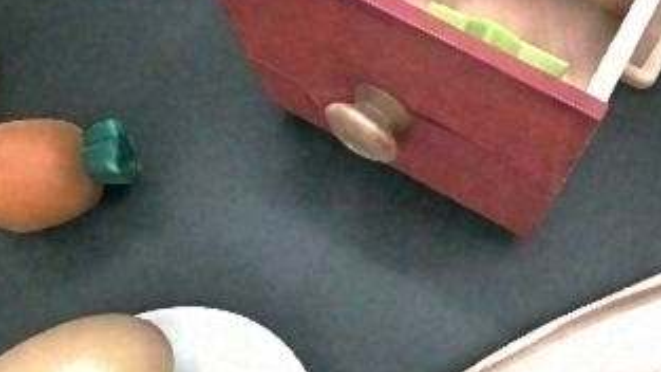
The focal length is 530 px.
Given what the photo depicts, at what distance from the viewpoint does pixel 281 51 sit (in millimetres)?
176

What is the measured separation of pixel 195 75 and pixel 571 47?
16.0 cm

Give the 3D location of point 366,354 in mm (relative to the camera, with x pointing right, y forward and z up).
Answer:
(16, 188, -57)

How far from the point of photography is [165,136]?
0.774 ft

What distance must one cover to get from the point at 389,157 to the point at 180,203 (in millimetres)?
96

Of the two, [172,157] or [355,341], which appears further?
[172,157]

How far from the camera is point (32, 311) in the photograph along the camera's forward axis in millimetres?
215

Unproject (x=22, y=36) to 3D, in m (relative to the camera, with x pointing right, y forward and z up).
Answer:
(-0.116, 0.265, 0.063)

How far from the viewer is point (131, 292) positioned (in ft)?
0.694

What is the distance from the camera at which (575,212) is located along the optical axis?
194 mm

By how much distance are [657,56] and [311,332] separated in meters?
0.186

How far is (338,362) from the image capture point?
18.9 centimetres

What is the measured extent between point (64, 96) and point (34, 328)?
9.0 cm

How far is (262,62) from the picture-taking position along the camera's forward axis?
19.3cm

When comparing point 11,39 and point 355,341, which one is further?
point 11,39

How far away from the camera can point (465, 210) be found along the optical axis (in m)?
0.202
